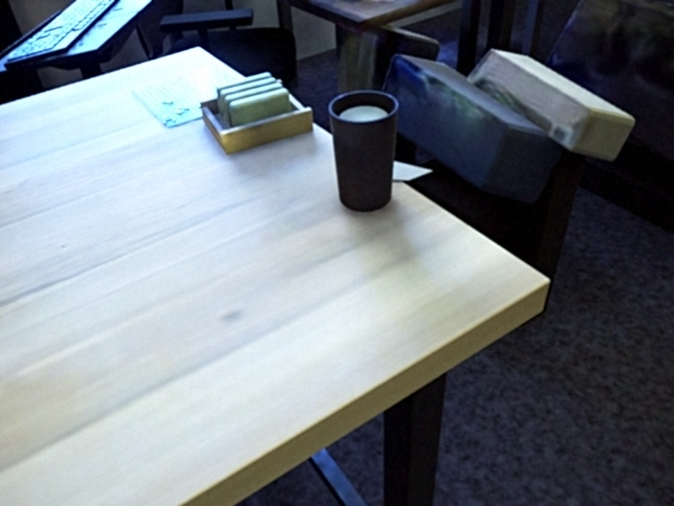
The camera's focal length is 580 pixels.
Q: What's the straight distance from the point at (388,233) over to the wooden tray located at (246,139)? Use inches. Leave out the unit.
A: 9.5
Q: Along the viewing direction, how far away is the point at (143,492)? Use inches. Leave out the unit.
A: 14.9
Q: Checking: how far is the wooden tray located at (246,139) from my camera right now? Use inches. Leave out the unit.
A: 28.0
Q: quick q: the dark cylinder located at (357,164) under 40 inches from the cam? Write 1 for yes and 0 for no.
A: 1
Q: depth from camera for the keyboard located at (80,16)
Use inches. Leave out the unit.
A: 44.4
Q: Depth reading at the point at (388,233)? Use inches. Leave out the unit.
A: 22.8
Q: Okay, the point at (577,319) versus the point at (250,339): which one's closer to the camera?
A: point at (250,339)
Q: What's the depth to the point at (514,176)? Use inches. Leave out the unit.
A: 49.5
